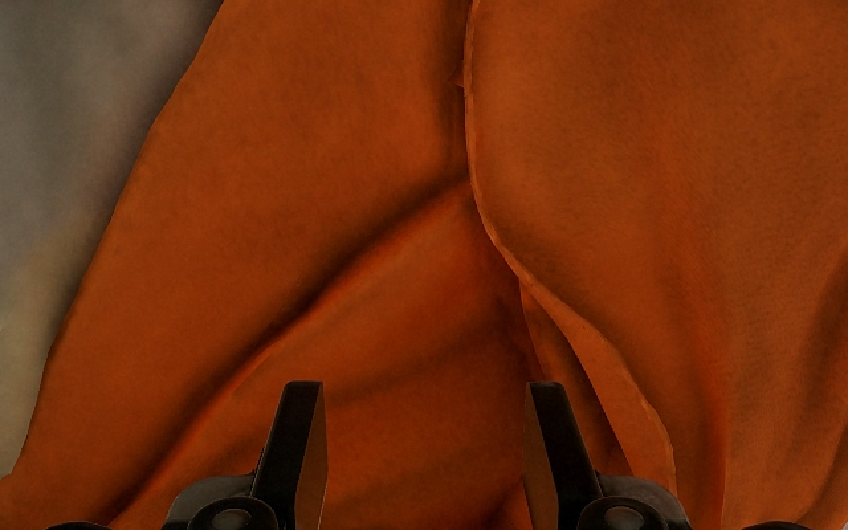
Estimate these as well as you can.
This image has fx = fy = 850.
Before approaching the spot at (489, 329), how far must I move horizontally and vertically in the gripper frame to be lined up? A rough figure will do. right: 2 cm and down: 3 cm
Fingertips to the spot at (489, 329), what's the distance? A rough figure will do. ~11 cm
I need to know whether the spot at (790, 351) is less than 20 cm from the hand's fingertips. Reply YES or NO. YES
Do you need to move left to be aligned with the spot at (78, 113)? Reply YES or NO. YES
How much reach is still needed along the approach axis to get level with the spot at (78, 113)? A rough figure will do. ~8 cm
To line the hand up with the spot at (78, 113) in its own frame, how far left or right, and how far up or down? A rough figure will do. left: 9 cm and up: 4 cm
